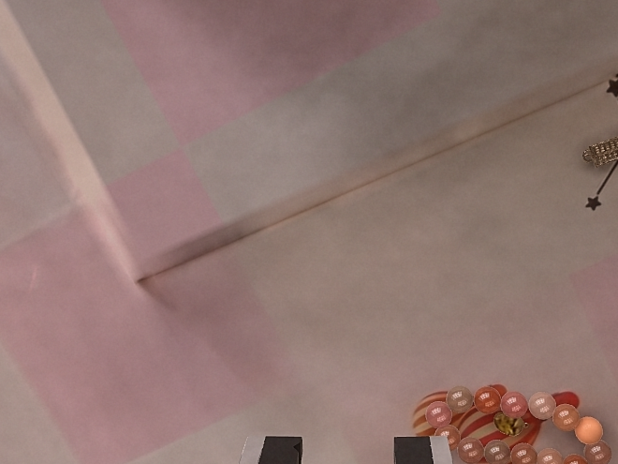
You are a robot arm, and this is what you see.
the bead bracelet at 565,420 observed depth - 10 in
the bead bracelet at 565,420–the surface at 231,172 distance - 6 in
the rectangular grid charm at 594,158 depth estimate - 10 in
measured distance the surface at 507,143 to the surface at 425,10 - 2 in
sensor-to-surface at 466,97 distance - 10 in
